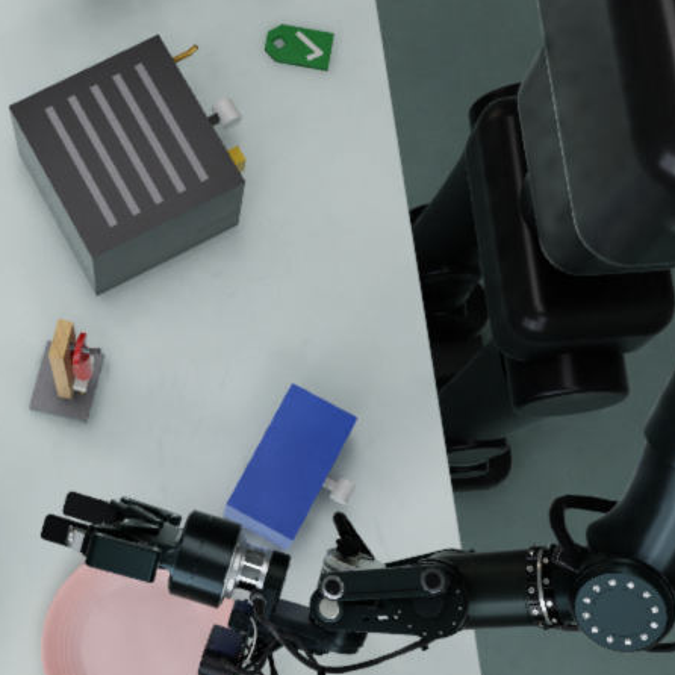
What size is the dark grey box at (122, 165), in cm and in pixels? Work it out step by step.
Actual span ≈ 21.4 cm
Edges: (47, 204), (235, 108)
Span in pixels = √((235 − 47)² + (204 − 108)²) = 211 px
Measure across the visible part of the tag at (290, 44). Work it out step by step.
Actual span ≈ 7.2 cm
Edges: (266, 40), (331, 52)
Span in pixels = √((331 − 266)² + (52 − 40)²) = 66 px
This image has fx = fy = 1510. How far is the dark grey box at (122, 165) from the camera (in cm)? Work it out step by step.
Distance = focal length × actual span ÷ span in pixels = 1510 × 21.4 ÷ 211 = 153.1 cm
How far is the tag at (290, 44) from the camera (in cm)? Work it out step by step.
Distance = focal length × actual span ÷ span in pixels = 1510 × 7.2 ÷ 66 = 164.7 cm
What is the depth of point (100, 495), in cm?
150.4
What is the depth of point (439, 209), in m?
1.85
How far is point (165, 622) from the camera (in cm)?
146.4
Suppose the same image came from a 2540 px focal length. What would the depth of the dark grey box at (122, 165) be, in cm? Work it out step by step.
Distance = focal length × actual span ÷ span in pixels = 2540 × 21.4 ÷ 211 = 257.6 cm
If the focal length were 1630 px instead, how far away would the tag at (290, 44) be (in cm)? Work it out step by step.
Distance = focal length × actual span ÷ span in pixels = 1630 × 7.2 ÷ 66 = 177.8 cm
